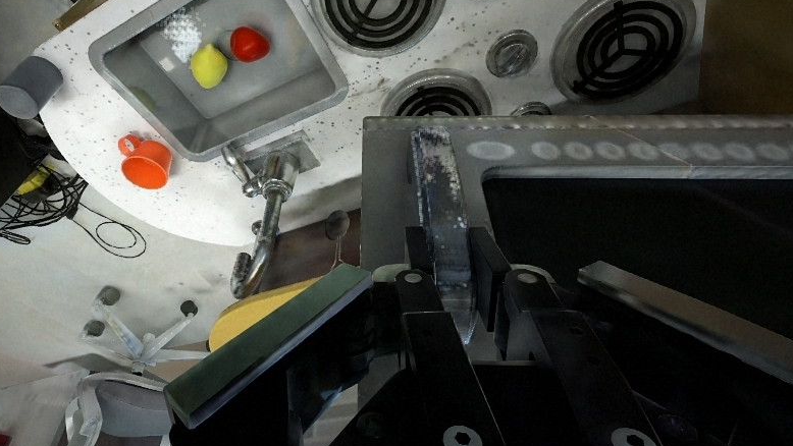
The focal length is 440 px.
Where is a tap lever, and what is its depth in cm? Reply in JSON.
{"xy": [227, 155], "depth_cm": 54.9}
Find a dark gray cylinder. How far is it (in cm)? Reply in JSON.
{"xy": [37, 75], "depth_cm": 47.5}
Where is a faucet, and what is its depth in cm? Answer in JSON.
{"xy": [241, 283], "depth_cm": 47.5}
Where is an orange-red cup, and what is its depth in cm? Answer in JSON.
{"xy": [153, 174], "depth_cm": 59.5}
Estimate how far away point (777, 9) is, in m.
0.334
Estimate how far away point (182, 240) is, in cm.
163.7
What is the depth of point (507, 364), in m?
0.093
